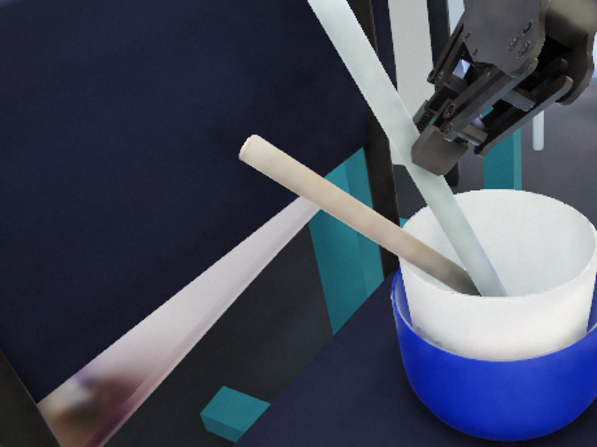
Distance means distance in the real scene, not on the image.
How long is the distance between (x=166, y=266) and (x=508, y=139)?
0.852 metres

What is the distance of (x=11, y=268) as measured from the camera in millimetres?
243

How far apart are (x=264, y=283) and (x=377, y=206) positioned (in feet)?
2.844

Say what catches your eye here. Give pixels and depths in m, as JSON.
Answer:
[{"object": "blue round container", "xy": [449, 378], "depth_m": 0.310}, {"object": "long thin rod", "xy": [447, 207], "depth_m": 0.274}]

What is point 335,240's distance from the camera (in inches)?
23.40

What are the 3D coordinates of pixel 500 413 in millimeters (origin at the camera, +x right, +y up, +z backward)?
(104, -98, -308)

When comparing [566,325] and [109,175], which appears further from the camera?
[566,325]

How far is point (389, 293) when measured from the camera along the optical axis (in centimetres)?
45.8

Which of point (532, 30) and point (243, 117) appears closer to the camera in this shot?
point (532, 30)

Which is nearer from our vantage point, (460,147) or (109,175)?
(460,147)

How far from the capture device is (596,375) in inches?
12.24

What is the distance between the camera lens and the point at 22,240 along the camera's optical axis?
0.243 metres

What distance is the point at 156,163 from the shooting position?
28.3 centimetres

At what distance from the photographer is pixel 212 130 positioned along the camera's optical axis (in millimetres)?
304

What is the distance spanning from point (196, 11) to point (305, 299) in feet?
3.206

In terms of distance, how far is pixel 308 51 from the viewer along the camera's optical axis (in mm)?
345

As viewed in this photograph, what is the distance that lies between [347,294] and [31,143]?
437mm

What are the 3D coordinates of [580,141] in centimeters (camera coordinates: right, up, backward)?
(74.5, 21.5, -153.0)
